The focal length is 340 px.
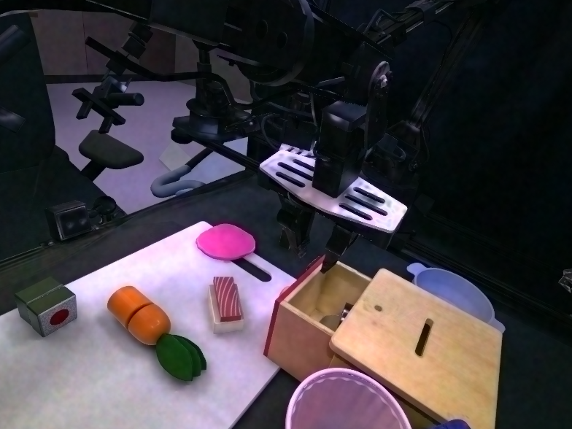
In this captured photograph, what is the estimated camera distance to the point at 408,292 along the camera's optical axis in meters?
0.39

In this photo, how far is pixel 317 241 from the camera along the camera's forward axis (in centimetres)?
64.3

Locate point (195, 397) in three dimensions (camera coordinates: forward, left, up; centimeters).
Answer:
(35.5, 9.1, -18.8)

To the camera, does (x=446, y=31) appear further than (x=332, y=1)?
No

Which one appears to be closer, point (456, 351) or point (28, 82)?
point (456, 351)

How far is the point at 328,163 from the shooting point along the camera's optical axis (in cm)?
29.8

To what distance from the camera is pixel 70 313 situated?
1.298 ft

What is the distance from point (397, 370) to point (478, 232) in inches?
23.59

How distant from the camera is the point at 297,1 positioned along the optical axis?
15.3 centimetres

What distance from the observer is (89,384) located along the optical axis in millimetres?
349

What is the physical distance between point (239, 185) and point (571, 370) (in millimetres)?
673

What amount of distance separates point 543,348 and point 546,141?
0.39m

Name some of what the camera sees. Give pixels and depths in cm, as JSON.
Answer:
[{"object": "toy sushi block", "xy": [222, 325], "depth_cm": 41.7}, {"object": "orange toy carrot", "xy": [179, 365], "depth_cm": 35.7}, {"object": "toy salmon sushi", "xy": [222, 297], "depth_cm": 43.3}, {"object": "pink slab", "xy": [233, 237], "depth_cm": 58.4}]

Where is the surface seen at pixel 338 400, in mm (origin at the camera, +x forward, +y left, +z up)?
(304, -49, -168)

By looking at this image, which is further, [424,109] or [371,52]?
[424,109]

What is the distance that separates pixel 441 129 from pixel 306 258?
0.47 meters

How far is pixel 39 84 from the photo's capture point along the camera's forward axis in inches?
37.26

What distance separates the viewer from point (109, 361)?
1.220ft
